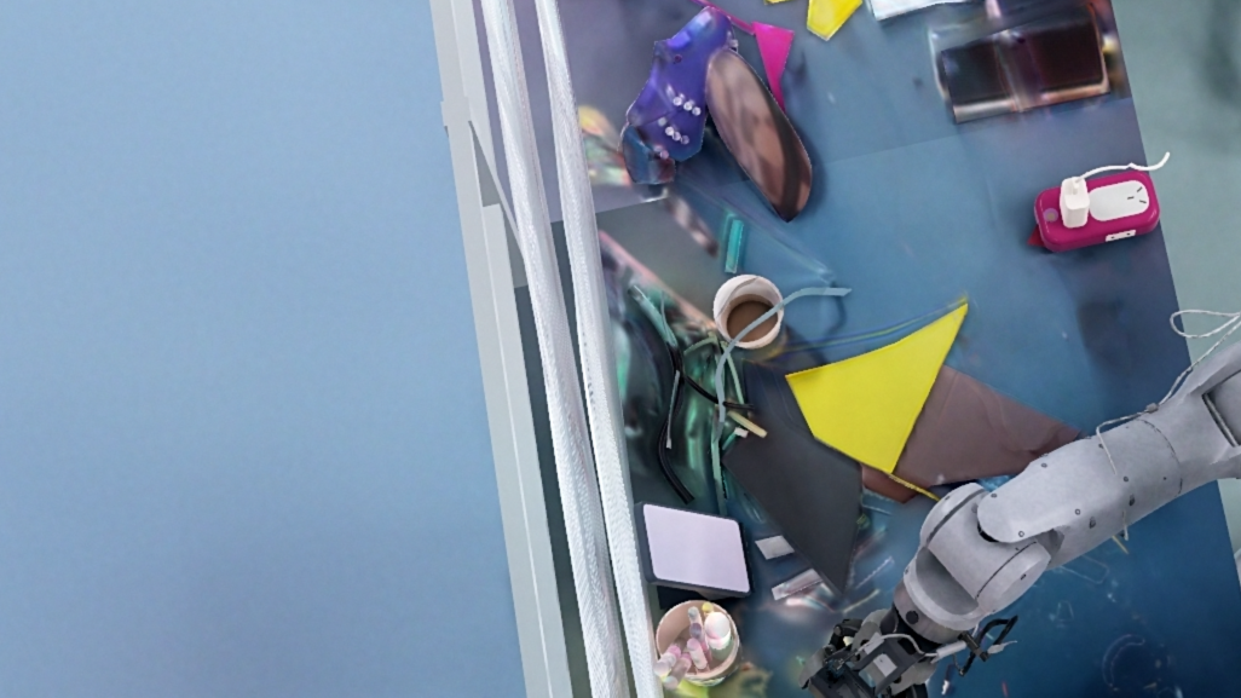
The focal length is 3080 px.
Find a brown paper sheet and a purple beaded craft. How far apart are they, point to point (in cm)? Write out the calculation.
Brown paper sheet: at (990, 436), depth ~ 308.8 cm
Purple beaded craft: at (671, 103), depth ~ 316.0 cm
Offset across the image ~ 46.3 cm
Depth offset = 316.0 - 308.8 = 7.2 cm
Distance = sqrt(offset across the image**2 + depth offset**2) = sqrt(46.3**2 + 7.2**2) = 46.9 cm
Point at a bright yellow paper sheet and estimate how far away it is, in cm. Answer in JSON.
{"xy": [881, 387], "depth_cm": 311.2}
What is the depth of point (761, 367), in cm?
313.2
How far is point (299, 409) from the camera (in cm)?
316.1
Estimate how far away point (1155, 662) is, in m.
3.00
